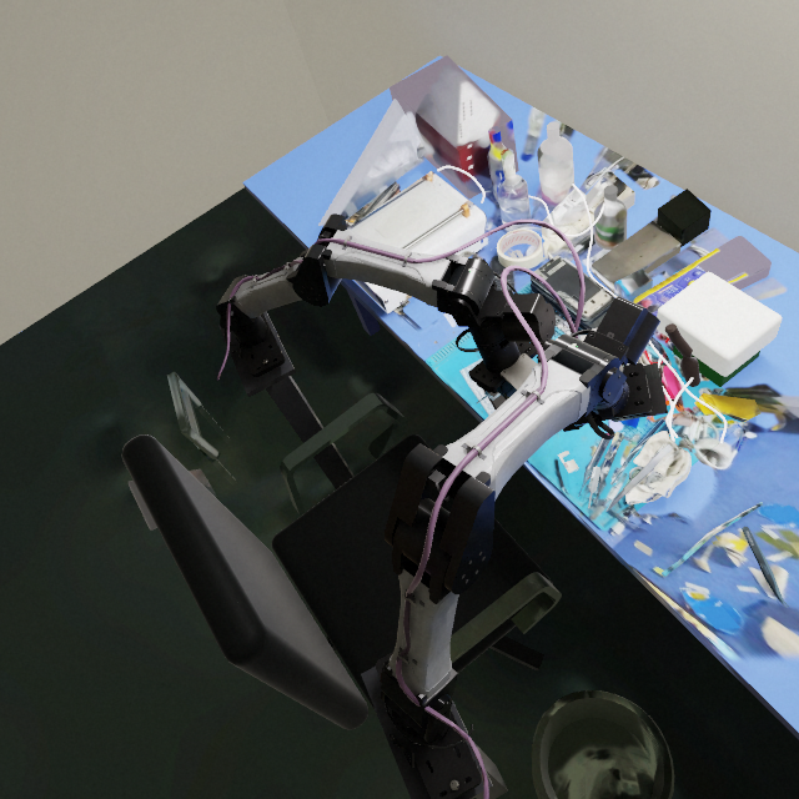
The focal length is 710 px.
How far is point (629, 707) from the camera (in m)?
1.332
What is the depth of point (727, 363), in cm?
107.1
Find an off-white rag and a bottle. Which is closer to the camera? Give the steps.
Off-white rag: at (669, 467), depth ~ 107.2 cm
Bottle: at (614, 235), depth ~ 133.9 cm
Comparison: 107.2 < 133.9
Answer: off-white rag
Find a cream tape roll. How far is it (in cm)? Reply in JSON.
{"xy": [522, 239], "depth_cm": 142.7}
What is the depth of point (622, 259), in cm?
132.4
